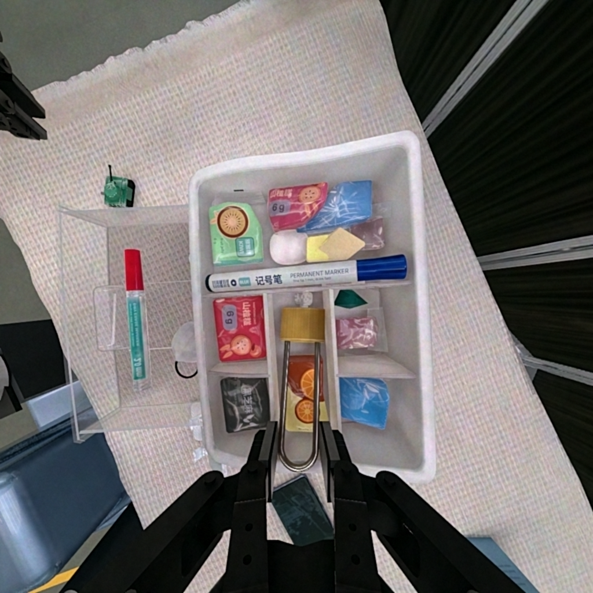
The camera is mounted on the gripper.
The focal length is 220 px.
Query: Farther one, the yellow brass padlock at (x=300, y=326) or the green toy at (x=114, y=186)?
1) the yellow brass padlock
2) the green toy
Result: 2) the green toy
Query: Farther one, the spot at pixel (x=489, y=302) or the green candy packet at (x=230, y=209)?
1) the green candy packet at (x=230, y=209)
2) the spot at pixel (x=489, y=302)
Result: 2) the spot at pixel (x=489, y=302)
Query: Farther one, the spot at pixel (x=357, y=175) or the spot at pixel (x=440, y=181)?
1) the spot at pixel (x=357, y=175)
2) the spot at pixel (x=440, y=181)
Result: 2) the spot at pixel (x=440, y=181)
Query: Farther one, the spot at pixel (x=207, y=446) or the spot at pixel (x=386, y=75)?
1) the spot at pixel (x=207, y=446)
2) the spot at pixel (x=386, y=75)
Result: 2) the spot at pixel (x=386, y=75)
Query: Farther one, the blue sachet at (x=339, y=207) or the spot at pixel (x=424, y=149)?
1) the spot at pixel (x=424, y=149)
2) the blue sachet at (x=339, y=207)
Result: 1) the spot at pixel (x=424, y=149)
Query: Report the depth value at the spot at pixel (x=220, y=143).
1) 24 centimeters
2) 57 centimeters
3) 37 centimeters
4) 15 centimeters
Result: 3) 37 centimeters
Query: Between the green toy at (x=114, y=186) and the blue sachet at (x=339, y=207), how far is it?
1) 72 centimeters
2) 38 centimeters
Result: 2) 38 centimeters
